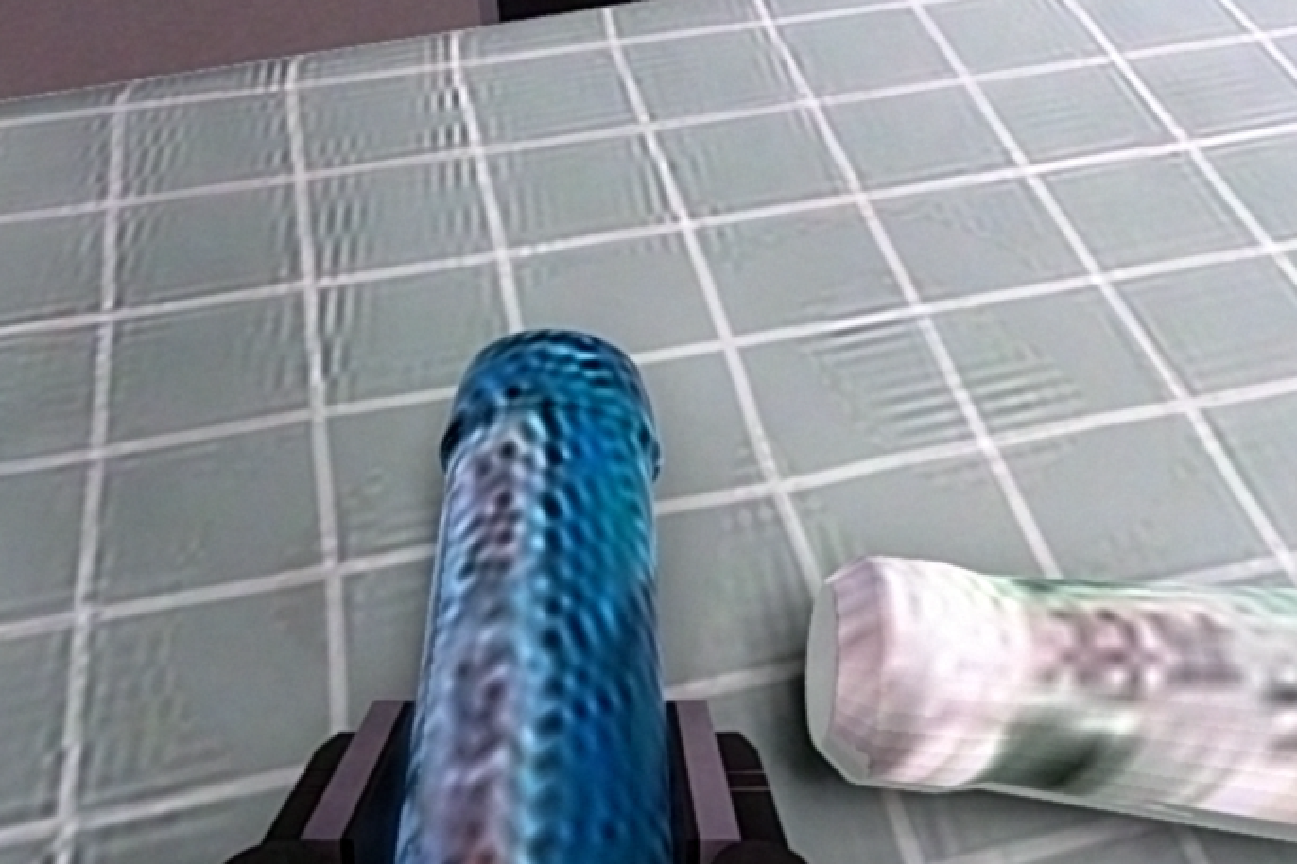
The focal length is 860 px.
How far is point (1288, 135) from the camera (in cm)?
24.3
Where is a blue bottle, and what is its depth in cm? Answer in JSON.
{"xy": [549, 658], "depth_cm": 12.4}
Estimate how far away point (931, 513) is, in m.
0.18
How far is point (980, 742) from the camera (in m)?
0.13
